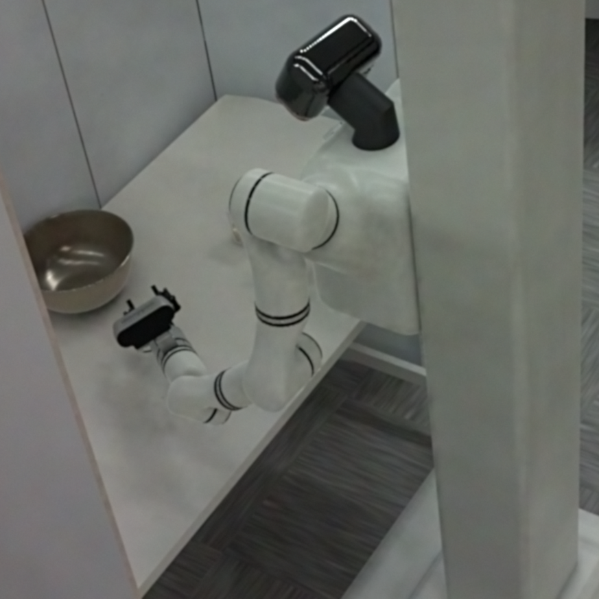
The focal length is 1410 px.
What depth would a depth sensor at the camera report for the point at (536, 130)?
1.67 m
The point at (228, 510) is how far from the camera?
3.04 m
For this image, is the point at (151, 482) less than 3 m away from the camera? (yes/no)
Yes
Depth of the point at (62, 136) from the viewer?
2.50 m
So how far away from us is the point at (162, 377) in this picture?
2.30 m
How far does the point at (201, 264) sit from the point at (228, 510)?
0.74 m
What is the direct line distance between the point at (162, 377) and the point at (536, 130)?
0.87 m
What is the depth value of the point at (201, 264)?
2.50 m
